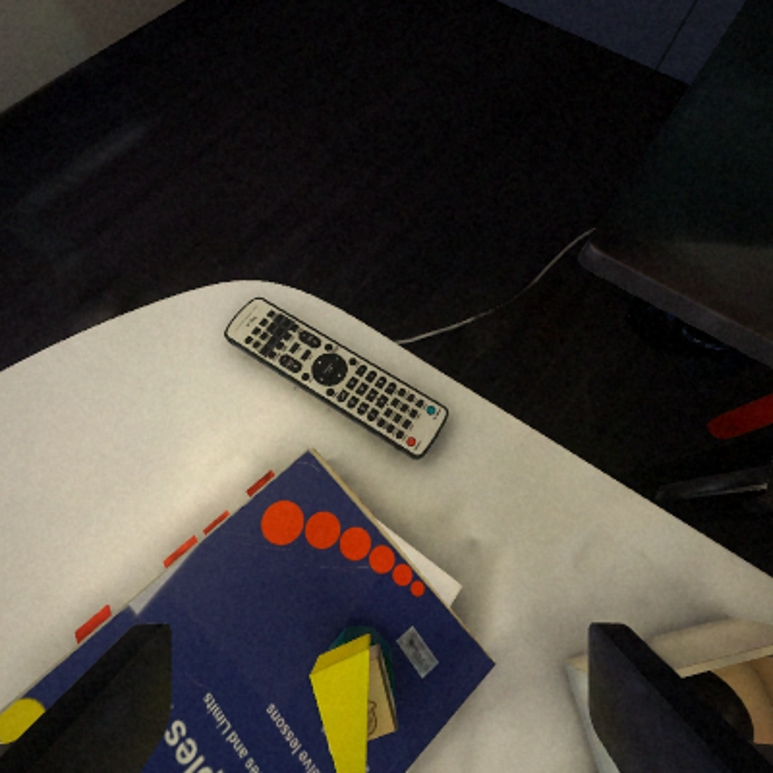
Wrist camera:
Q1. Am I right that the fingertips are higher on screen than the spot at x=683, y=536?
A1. No.

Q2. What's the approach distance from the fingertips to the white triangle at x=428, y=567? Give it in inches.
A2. 6.9 inches in the pointing direction.

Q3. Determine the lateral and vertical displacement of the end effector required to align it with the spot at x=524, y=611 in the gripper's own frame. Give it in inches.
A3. In the gripper frame, pointing the fingers straight at the spot at x=524, y=611 calls for a shift of 4.1 inches to the right and 4.2 inches down.

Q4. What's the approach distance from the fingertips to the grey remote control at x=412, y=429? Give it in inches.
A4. 9.0 inches in the pointing direction.

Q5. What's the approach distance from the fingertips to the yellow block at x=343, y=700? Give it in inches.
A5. 2.5 inches in the pointing direction.

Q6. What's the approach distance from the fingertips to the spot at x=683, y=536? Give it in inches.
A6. 8.7 inches in the pointing direction.

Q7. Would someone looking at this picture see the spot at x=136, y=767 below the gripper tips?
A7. Yes.

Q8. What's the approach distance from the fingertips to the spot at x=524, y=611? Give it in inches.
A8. 8.0 inches in the pointing direction.

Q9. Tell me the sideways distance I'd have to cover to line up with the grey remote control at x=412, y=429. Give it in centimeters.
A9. Something like 2.6 centimeters to the right.

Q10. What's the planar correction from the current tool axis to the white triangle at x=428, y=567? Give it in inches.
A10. To line the gripper up with the white triangle at x=428, y=567 in its own frame, it should move 1.2 inches to the right and 2.4 inches down.

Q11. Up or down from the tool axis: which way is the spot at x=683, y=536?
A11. In the gripper's frame, the vertical direction toward the spot at x=683, y=536 is down.

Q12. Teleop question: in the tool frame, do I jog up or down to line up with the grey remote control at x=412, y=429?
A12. The gripper should go up.

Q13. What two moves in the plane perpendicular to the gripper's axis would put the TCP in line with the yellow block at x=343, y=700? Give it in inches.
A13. The gripper should go 0.6 inches to the left and 2.6 inches down.

